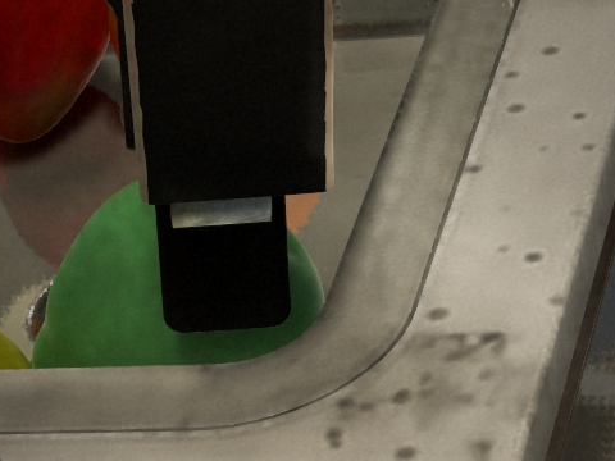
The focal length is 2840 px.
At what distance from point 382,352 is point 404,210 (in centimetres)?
3.7

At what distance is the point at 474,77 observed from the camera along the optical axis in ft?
1.61

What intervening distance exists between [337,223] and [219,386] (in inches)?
6.38

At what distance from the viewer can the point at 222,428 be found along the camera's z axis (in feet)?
1.39

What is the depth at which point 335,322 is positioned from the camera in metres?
0.44

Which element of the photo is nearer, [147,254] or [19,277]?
[147,254]

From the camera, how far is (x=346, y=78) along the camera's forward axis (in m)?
0.64

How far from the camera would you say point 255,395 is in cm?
42.6

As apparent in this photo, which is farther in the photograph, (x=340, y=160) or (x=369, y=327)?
(x=340, y=160)

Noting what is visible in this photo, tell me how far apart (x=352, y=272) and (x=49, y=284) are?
156 mm

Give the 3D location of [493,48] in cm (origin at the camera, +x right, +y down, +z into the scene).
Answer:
(3.3, -3.2, 50.0)

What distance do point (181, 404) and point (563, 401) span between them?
0.06 metres

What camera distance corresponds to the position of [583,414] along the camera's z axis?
0.43 metres

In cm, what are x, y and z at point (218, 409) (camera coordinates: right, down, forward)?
(-1.3, 2.7, 42.6)

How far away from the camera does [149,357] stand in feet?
1.69

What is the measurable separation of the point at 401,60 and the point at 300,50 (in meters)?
0.22

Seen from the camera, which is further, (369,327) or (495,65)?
(495,65)

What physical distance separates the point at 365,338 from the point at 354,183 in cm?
16.9

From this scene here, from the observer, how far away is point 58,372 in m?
0.44

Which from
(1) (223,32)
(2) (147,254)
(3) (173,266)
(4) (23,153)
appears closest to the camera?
(1) (223,32)

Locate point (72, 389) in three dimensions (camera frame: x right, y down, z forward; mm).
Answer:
(-36, 24, 437)

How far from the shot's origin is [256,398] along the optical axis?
1.397 ft

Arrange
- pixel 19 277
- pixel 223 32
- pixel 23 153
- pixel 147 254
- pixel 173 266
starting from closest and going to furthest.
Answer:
pixel 223 32 → pixel 173 266 → pixel 147 254 → pixel 19 277 → pixel 23 153
